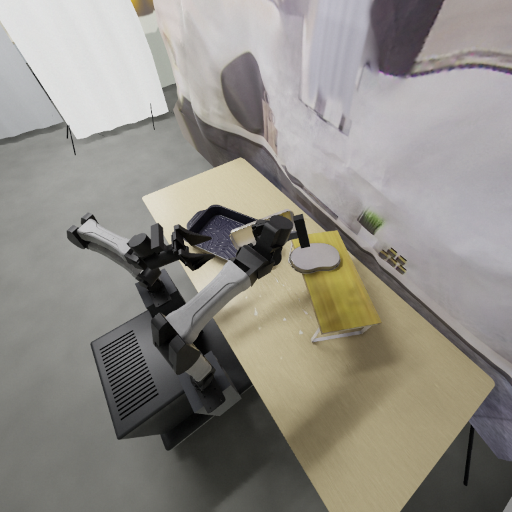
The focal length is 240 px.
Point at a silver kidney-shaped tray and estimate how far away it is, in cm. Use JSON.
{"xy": [305, 260], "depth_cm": 87.9}
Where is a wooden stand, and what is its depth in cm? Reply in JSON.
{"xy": [335, 293], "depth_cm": 82.4}
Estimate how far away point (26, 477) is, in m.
1.233
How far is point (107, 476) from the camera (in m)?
1.231
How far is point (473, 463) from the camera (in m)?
1.241
